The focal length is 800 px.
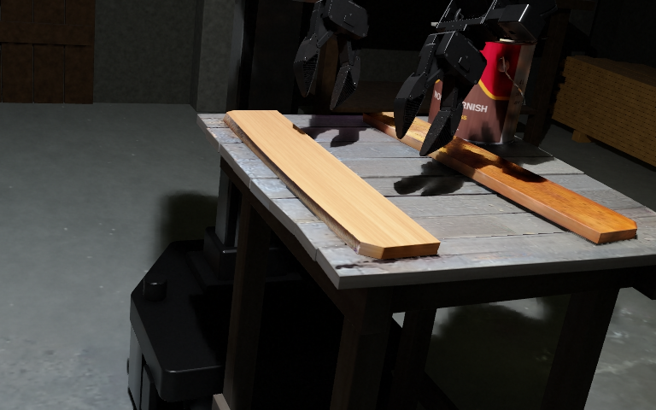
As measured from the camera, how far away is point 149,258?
8.732 feet

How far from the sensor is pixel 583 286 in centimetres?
114.5

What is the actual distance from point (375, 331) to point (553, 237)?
0.29 meters

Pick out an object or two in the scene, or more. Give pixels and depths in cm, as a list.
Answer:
- wooden plank (565, 209): 113.7 cm

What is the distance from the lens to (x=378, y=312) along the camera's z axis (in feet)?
3.13

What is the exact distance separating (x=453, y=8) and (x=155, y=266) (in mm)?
1104

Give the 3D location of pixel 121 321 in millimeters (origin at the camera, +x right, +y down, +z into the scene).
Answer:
(-588, 332, 2275)

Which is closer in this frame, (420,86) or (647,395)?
(420,86)

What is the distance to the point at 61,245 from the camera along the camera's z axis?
2.67 m

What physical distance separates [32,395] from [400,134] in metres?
1.27

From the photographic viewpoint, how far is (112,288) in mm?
2444

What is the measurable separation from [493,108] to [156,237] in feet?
5.47

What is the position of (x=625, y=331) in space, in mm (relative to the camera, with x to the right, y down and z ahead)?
(977, 417, 2620)

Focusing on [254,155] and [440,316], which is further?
[440,316]

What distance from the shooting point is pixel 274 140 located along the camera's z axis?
1261 millimetres

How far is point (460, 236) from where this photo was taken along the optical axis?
1.05 m

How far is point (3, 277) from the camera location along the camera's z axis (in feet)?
7.94

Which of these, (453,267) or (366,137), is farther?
(366,137)
